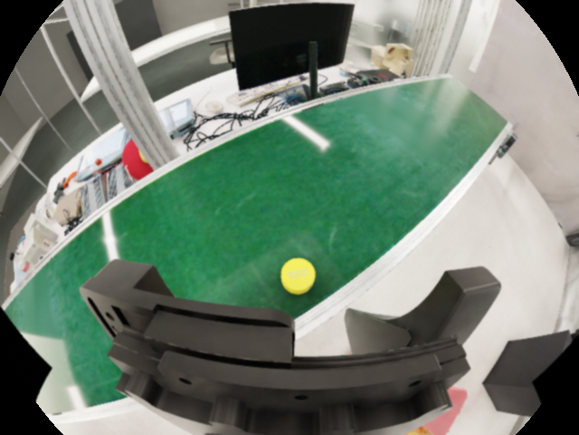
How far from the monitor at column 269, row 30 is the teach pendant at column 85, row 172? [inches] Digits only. 33
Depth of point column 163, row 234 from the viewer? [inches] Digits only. 9
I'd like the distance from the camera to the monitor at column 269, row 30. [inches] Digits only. 20
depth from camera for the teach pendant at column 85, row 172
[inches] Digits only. 22
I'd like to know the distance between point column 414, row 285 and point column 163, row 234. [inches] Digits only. 18
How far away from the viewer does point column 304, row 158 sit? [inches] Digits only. 11
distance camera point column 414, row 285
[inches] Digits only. 15
